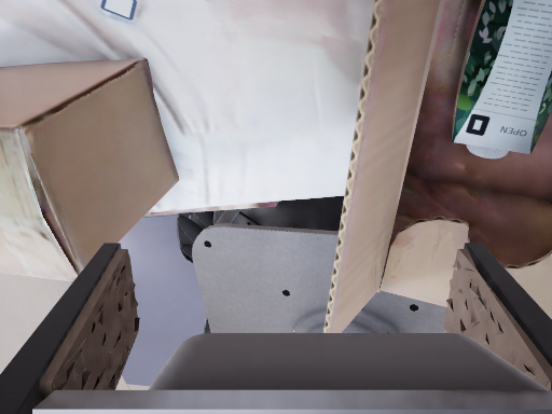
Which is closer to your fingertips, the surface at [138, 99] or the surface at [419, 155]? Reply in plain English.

Of the surface at [419, 155] and the surface at [138, 99], the fingertips are closer to the surface at [419, 155].

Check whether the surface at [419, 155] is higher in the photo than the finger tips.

Yes.

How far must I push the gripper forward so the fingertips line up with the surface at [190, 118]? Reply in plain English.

Ignoring sideways offset, the surface at [190, 118] is ahead of the fingertips along the tool axis by 30.0 cm.

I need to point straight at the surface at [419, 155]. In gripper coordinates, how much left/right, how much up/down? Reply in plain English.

In the gripper frame, pointing the fingers straight at the surface at [419, 155] calls for a shift of 10.1 cm right and 4.4 cm down.

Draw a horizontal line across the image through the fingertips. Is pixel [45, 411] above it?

No.

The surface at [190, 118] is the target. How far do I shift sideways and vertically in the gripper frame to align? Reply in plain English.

In the end effector's frame, pointing the fingers straight at the surface at [190, 118] calls for a shift of 7.5 cm left and 3.2 cm down.

